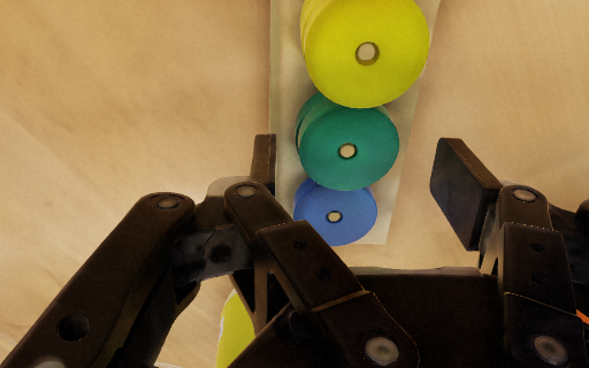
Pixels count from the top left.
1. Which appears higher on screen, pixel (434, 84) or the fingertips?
Pixel (434, 84) is higher in the image.
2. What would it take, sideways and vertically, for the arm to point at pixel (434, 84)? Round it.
Translate 4 cm to the right and 2 cm up.
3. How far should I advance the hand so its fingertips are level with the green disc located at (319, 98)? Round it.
2 cm in the pointing direction.
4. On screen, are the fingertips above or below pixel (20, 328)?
The fingertips appear above pixel (20, 328) in the frame.
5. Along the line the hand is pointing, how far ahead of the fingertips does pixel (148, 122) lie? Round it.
4 cm forward.
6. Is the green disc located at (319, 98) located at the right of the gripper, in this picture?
no
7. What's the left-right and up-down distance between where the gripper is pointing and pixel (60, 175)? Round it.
The offset is 13 cm to the left and 3 cm down.
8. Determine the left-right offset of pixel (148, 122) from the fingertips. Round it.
8 cm to the left or so.
